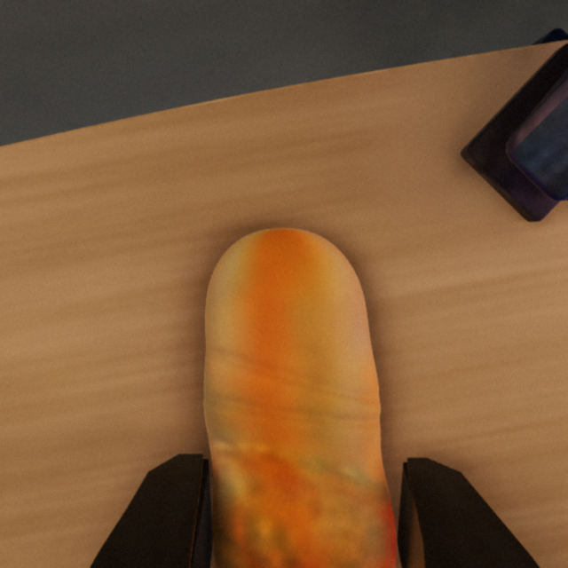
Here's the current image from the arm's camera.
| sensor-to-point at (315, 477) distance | 119 mm |
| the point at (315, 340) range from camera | 117 mm |
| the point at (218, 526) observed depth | 118 mm |
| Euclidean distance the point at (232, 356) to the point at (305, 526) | 36 mm |
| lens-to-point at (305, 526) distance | 114 mm |
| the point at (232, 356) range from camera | 118 mm |
